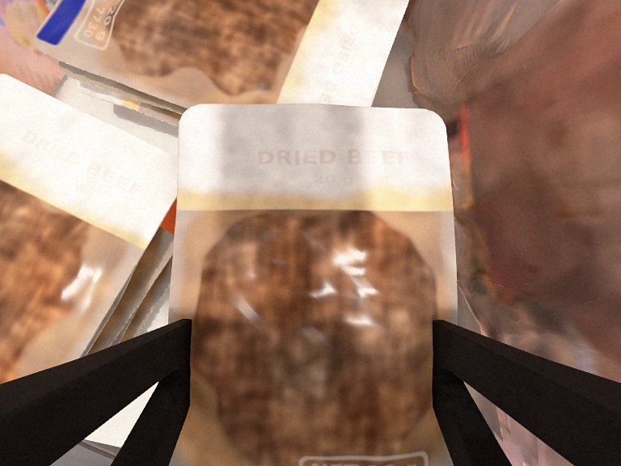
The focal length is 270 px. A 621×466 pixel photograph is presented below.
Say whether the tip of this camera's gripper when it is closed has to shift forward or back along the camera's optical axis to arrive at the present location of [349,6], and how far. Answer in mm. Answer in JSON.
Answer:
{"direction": "forward", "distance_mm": 22}

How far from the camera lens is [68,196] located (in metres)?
0.087

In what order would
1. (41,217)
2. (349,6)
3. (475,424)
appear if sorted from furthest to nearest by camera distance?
1. (349,6)
2. (41,217)
3. (475,424)

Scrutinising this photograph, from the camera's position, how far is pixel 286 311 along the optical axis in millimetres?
71

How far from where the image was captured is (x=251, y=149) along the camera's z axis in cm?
8.0

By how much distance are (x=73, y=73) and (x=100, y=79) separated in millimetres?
11

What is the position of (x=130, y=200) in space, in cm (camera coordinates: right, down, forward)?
(-6.0, -1.1, 8.8)

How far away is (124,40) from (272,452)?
0.138m

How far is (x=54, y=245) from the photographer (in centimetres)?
8.1

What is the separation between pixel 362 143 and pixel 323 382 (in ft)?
0.220

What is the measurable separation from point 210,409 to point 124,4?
0.136 meters

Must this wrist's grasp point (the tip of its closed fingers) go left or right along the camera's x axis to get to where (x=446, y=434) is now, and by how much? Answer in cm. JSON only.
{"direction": "right", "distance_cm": 3.3}

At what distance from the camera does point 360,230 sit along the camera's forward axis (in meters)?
0.073

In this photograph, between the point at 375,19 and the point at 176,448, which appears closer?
the point at 176,448

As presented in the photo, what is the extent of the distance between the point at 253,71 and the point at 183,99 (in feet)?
0.088

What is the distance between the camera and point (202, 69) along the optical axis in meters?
0.094

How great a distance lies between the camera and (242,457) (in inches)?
2.71

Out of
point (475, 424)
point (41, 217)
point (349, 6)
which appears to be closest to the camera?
point (475, 424)

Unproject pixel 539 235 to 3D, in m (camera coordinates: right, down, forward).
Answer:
(0.066, 0.001, 0.077)

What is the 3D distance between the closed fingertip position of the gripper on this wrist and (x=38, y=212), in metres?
0.093

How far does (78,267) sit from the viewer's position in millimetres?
81

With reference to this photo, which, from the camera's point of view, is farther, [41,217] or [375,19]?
[375,19]

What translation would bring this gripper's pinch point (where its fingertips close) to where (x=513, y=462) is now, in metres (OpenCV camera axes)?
(0.073, 0.052, 0.014)

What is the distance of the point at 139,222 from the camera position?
8.7 cm

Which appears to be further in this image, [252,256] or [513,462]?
[513,462]

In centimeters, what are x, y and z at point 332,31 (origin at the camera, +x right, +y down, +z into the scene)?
(0.8, -7.7, 10.1)

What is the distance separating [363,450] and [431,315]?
3.9 centimetres
